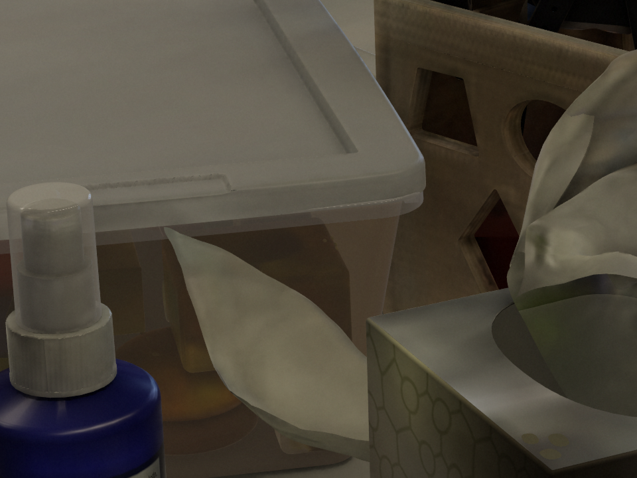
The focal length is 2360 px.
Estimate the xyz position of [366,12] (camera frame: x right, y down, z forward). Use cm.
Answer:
(2.9, -13.9, 144.5)

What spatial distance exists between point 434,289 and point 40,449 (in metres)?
0.397

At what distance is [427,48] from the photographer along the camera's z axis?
0.944 metres

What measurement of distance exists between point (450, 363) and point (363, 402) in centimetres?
14.1

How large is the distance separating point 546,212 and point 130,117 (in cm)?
27.8

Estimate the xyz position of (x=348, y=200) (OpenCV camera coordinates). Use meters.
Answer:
(0.010, -0.013, 0.816)

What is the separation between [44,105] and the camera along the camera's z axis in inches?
36.10

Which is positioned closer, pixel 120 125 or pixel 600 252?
pixel 600 252

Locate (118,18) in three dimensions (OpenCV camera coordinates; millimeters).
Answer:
(-87, -96, 1027)

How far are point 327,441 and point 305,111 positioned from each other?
0.618 feet

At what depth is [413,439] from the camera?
0.660 meters

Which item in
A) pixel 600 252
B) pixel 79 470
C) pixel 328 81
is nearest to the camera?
pixel 79 470

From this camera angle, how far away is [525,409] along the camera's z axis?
0.617 meters

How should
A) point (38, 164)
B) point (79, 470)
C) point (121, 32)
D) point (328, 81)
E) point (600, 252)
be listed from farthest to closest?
1. point (121, 32)
2. point (328, 81)
3. point (38, 164)
4. point (600, 252)
5. point (79, 470)

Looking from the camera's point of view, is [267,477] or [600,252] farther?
[267,477]

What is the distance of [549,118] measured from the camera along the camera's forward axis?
1.037m

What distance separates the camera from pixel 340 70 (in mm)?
930

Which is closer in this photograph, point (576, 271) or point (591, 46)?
point (576, 271)

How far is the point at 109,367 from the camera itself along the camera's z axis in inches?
24.26

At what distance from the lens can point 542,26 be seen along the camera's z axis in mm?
945

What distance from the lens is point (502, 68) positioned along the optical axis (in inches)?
35.95

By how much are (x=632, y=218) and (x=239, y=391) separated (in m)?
0.180

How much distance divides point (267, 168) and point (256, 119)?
0.238ft
